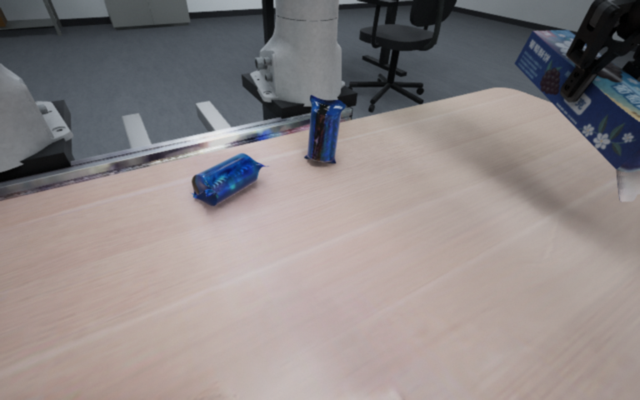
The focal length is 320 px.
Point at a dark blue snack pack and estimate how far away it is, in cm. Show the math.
Location: (221, 188)
Edges: (193, 196), (259, 163)
Apparent size = √((259 - 193)² + (196 - 163)²) = 74 px
True size ≈ 9.3 cm
Distance from the camera = focal length × true size / apparent size = 320 × 9.3 / 74 = 40.2 cm
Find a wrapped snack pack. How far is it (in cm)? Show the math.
Location: (320, 116)
Edges: (317, 160), (328, 100)
Apparent size = √((328 - 317)² + (160 - 100)²) = 61 px
True size ≈ 8.6 cm
Distance from the camera = focal length × true size / apparent size = 320 × 8.6 / 61 = 45.1 cm
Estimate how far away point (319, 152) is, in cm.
45.9
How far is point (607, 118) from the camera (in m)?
0.337
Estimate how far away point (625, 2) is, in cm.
29.0
